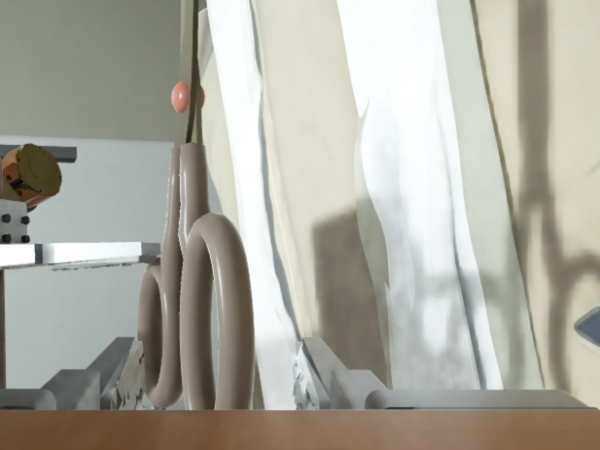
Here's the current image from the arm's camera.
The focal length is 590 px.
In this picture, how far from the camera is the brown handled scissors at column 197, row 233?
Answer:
around 6.8 inches
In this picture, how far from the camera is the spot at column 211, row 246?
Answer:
around 6.5 inches
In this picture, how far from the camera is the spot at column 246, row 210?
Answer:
around 19.1 inches
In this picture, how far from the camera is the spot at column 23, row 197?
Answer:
around 20.9 inches
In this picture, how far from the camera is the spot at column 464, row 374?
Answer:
around 11.6 inches
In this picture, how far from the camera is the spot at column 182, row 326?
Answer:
around 7.2 inches
